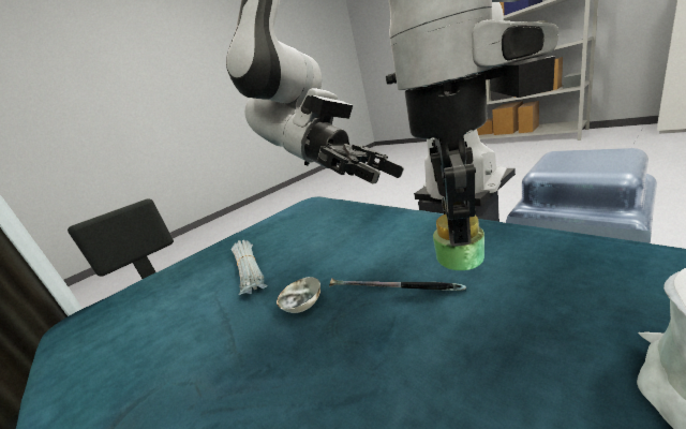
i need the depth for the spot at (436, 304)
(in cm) about 39.4 centimetres
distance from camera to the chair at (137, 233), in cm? about 106.2 centimetres
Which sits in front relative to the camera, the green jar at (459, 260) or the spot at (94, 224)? the green jar at (459, 260)
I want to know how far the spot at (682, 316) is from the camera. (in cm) about 19.7 centimetres
